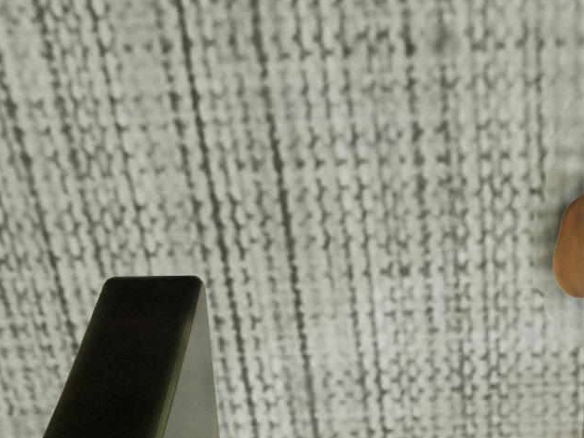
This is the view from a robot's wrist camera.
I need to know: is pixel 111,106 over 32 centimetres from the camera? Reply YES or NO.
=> NO
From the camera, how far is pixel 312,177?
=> The distance between the lens and pixel 312,177 is 19 centimetres.
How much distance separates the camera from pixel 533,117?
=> Looking through the camera, pixel 533,117 is about 18 centimetres away.
